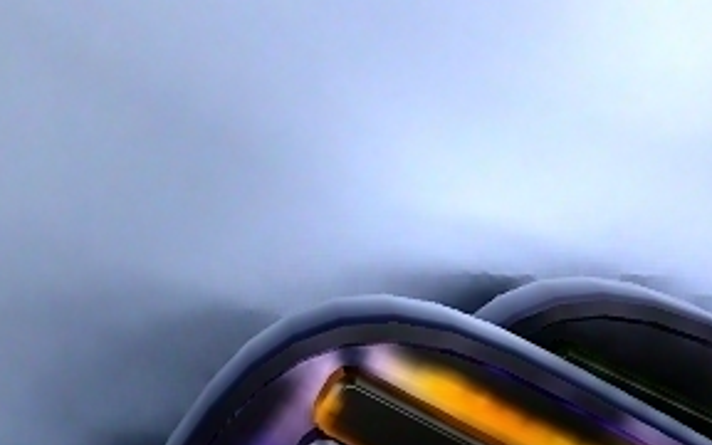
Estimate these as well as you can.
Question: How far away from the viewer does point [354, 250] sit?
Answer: about 8.5 centimeters

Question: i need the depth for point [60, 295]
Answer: about 8.4 centimeters

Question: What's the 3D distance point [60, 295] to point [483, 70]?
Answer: about 2.7 centimeters

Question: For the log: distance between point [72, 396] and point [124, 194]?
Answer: about 1.2 centimeters

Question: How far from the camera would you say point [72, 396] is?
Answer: about 8.5 centimeters

